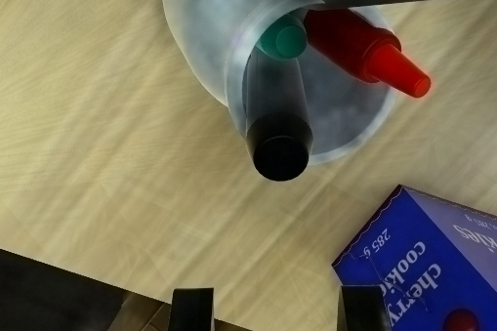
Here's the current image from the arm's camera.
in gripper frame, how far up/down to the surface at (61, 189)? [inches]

down: 3.0 inches

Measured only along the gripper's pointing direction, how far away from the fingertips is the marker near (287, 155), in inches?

1.2 inches

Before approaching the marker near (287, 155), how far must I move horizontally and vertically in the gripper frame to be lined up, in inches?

right: 0.1 inches, then up: 0.6 inches

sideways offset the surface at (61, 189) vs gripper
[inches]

left: 3.9 inches

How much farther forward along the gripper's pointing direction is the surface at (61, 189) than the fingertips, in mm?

130 millimeters

